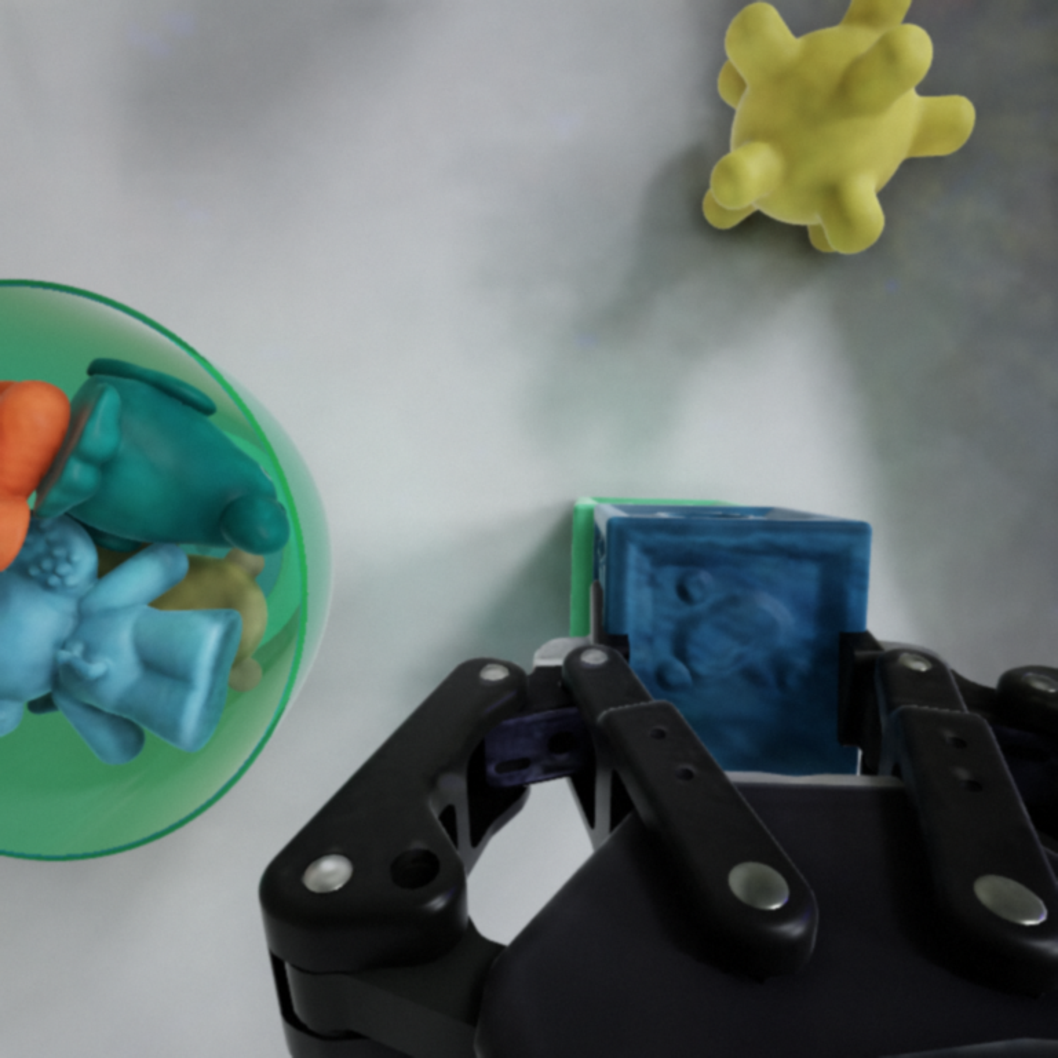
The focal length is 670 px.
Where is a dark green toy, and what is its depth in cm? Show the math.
Pixel: (181, 460)
Edges: (151, 542), (208, 397)
Size in the image = sqrt((208 - 151)^2 + (542 - 397)^2) = 156 px
Physical size: about 4.7 cm
Depth = focal length * physical size / size in the image = 670 * 4.7 / 156 = 20.2 cm
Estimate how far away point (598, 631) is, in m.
0.140
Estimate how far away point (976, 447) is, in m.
0.231
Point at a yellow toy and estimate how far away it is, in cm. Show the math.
Pixel: (806, 152)
Edges: (735, 109), (968, 138)
Size in the image = sqrt((968 - 735)^2 + (138 - 109)^2) = 235 px
Physical size: about 6.4 cm
Depth = focal length * physical size / size in the image = 670 * 6.4 / 235 = 18.2 cm
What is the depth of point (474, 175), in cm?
23.6
